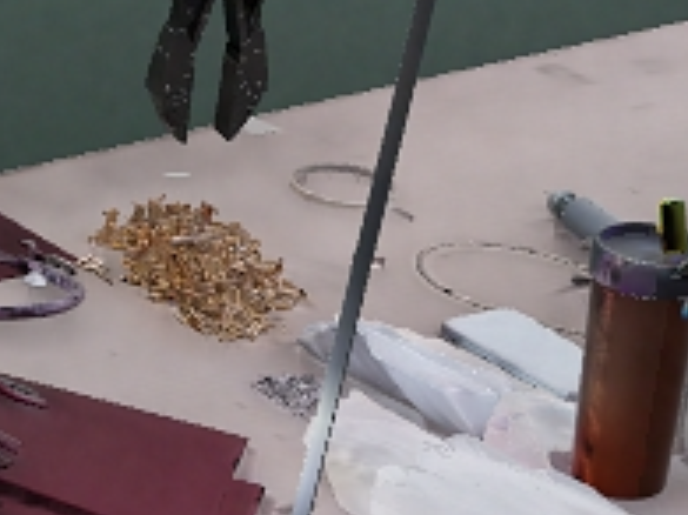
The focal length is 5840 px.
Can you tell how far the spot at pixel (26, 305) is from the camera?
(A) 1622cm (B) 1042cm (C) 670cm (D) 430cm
(D) 430cm
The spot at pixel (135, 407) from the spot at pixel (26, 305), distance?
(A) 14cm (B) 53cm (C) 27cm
(A) 14cm
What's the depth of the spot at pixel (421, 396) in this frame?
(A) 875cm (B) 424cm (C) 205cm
(B) 424cm
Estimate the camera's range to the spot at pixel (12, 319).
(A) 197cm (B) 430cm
(B) 430cm
